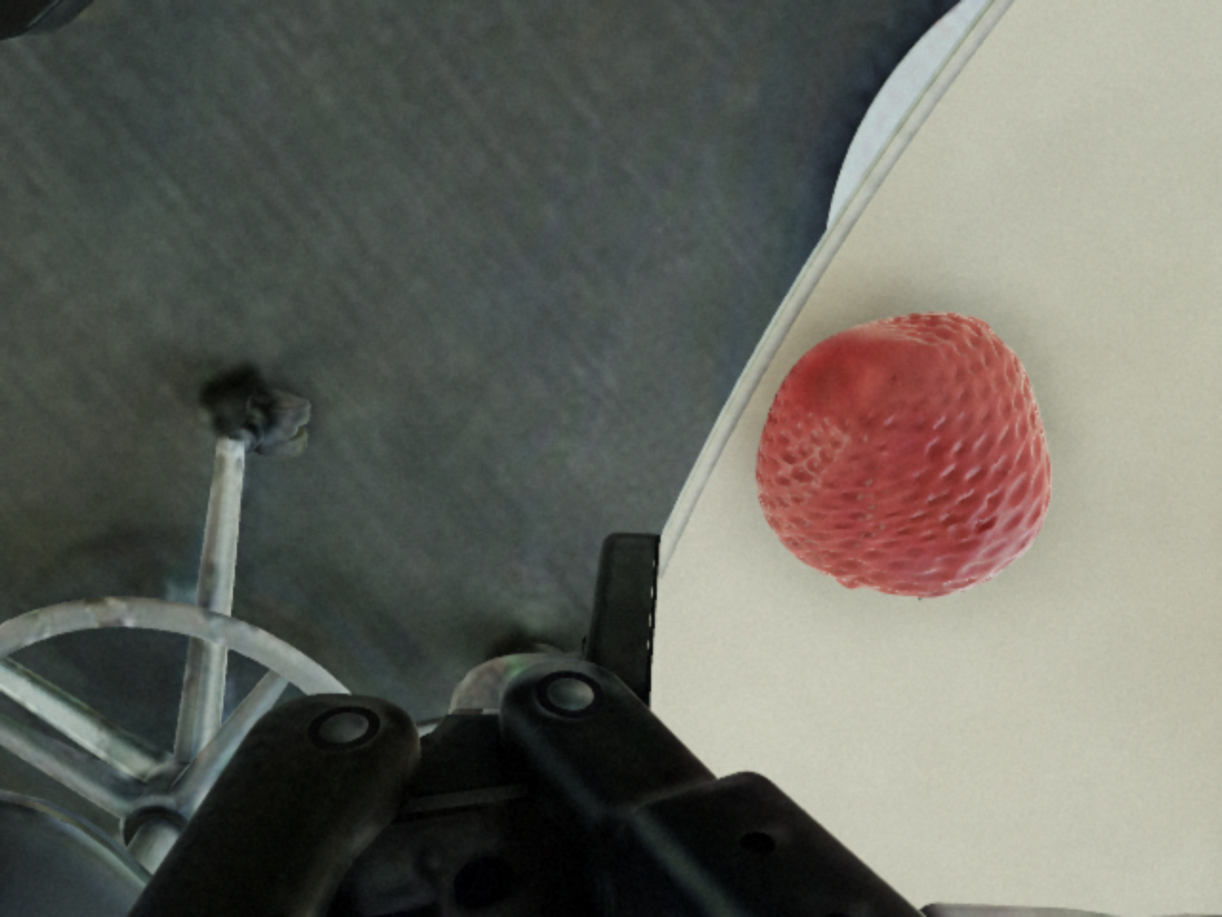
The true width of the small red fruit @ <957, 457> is 43 millimetres.
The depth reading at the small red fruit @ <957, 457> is 187 millimetres.
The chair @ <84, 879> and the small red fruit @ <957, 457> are 841 millimetres apart.
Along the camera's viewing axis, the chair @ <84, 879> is 878 millimetres out.
